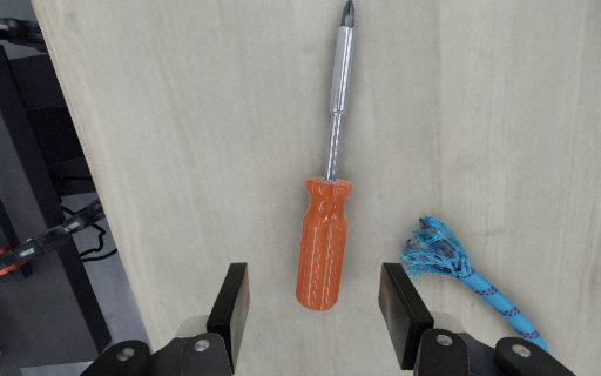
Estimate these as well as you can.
To aim at the surface at x=488, y=165, where should the TCP go, across and up or down?

right by 119 millimeters and up by 27 millimeters

lateral/vertical alignment correction for the surface at x=251, y=370

left by 47 millimeters and down by 149 millimeters

What's the planar correction from the current tool axis to the surface at x=559, y=24?

right by 145 millimeters and up by 112 millimeters

For alignment with the blue rope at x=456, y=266, would you move the gripper left or right?

right

